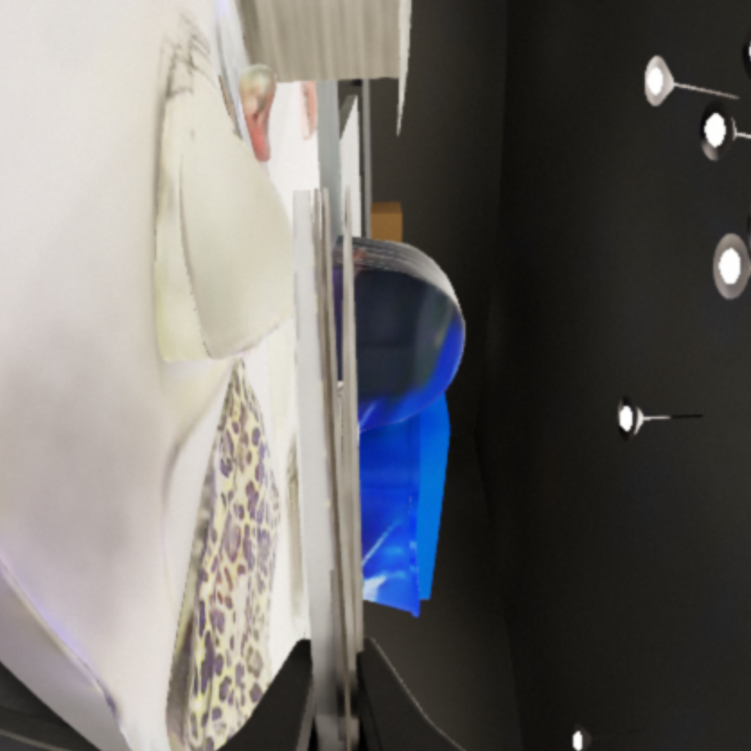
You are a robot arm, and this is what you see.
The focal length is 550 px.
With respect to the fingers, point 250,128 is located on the left.
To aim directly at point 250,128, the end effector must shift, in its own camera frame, up.
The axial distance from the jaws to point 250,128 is 26.5 centimetres.
